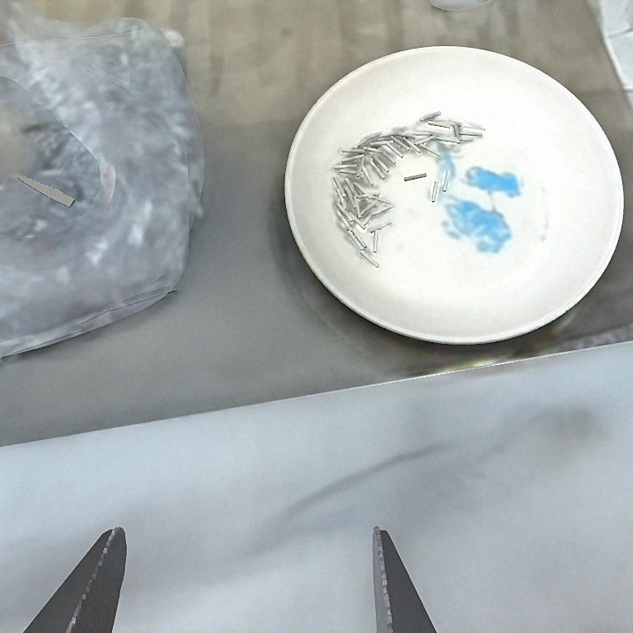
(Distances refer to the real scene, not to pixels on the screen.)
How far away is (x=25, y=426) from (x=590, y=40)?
28.0cm

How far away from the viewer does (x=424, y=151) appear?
26.2 cm

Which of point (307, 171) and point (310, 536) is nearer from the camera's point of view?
point (310, 536)

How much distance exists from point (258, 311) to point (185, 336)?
0.029 m

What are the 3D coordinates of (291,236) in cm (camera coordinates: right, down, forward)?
(-1.0, -3.1, 25.7)

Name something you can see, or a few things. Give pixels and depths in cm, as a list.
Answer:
- small grey tapered strip [58,195]: 25.9 cm

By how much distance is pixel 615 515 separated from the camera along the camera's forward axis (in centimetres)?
21.3

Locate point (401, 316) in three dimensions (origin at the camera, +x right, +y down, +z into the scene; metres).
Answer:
(0.030, 0.000, 0.234)

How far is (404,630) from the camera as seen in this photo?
6.9cm

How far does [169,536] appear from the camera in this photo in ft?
0.688

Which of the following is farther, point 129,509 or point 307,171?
point 307,171

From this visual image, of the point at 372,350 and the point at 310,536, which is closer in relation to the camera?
the point at 310,536

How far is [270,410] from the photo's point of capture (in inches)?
8.79

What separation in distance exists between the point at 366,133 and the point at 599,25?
0.122 metres

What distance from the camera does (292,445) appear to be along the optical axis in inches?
8.64

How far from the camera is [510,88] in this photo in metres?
0.262

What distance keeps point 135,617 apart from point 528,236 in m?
0.189

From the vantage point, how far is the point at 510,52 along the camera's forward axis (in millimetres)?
286
